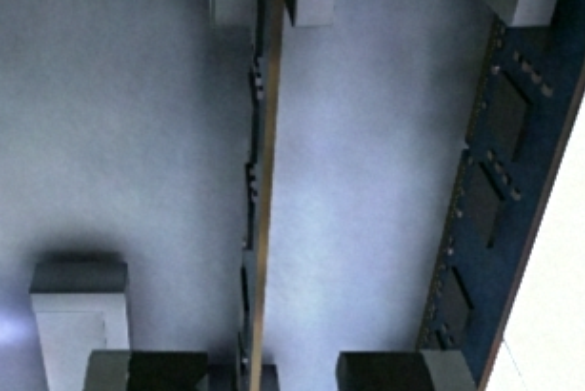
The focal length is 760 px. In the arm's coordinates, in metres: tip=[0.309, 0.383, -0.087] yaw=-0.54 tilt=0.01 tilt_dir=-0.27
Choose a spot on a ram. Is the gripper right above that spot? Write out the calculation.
Ram: at (263, 16)
Going straight down, the gripper lands at: (262, 321)
Error right in the picture ≈ -0.001 m
Error up in the picture ≈ 0.040 m
Picture right, in the arm's axes = (cos(yaw), sin(yaw)) = (cos(-0.54), sin(-0.54)) = (0.858, -0.514)
Picture up, in the arm's axes = (-sin(yaw), cos(yaw)) = (0.514, 0.858)
Move = error right × picture right + error up × picture up = -0.001 × (0.858, -0.514) + 0.040 × (0.514, 0.858) = (0.020, 0.035) m
Target = tip + move = (0.309, 0.383) + (0.020, 0.035) = (0.329, 0.418) m
Distance to move = √(0.020² + 0.035²) = 0.040 m
Lined up (within 0.02 m)? 0.040 ≥ 0.02, so no
